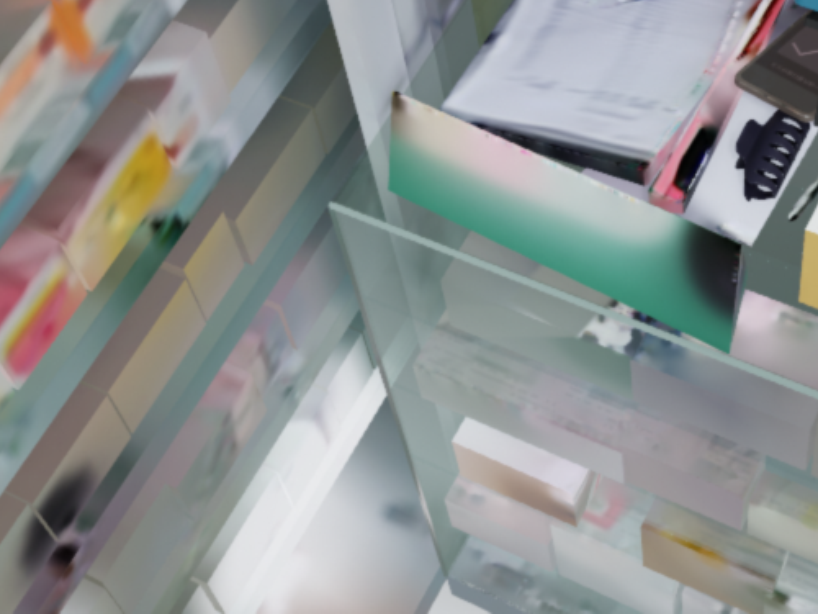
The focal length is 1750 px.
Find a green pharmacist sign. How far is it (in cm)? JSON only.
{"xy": [684, 270], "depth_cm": 128.2}
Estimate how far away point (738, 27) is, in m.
1.441
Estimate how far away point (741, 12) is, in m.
1.452
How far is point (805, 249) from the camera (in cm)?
125.4
